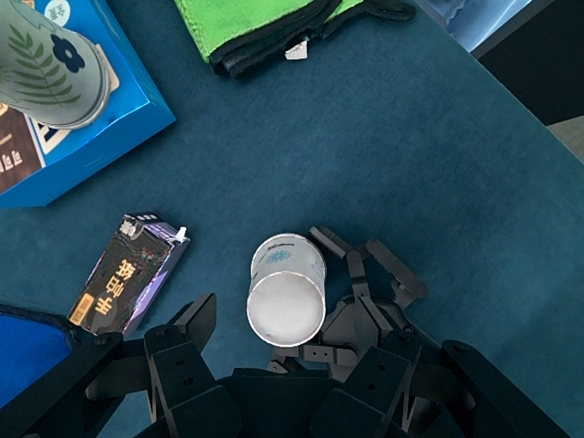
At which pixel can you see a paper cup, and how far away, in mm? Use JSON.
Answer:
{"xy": [279, 294], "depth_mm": 152}

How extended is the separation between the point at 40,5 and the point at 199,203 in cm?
17.7

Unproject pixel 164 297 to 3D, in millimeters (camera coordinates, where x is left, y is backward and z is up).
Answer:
(128, -243, -80)

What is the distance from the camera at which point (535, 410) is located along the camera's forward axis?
64 millimetres

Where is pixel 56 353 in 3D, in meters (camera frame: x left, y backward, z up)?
(0.219, -0.224, -0.125)

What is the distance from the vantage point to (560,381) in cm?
24.9

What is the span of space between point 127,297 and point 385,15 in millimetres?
337

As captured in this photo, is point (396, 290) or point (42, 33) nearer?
point (42, 33)

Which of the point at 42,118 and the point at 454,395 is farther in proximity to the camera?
the point at 42,118

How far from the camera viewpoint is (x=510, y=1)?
0.556 meters

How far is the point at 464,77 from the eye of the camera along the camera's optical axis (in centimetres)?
22.7

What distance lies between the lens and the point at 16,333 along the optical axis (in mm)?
237

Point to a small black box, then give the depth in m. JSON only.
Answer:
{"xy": [137, 247], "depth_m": 0.206}

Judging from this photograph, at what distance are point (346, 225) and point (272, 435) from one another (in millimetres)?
195

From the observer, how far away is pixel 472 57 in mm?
226

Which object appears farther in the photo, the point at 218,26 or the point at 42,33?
the point at 218,26

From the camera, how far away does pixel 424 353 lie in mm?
94

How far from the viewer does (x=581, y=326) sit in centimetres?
24.5
